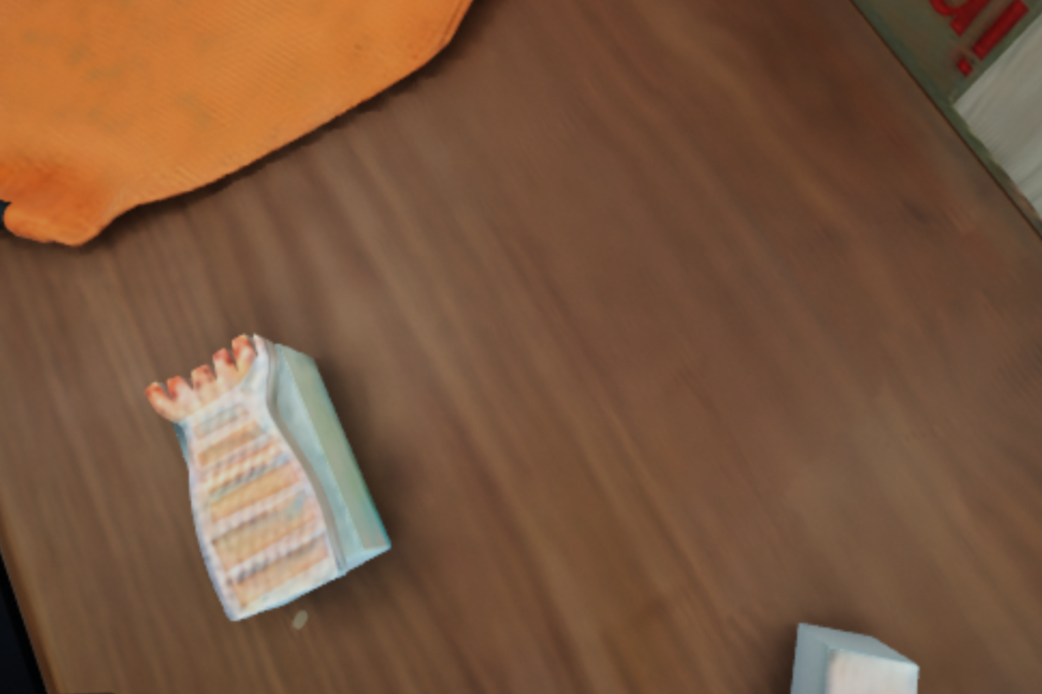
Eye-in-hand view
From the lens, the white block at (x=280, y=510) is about 0.181 m away.
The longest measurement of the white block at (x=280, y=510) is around 0.072 m.
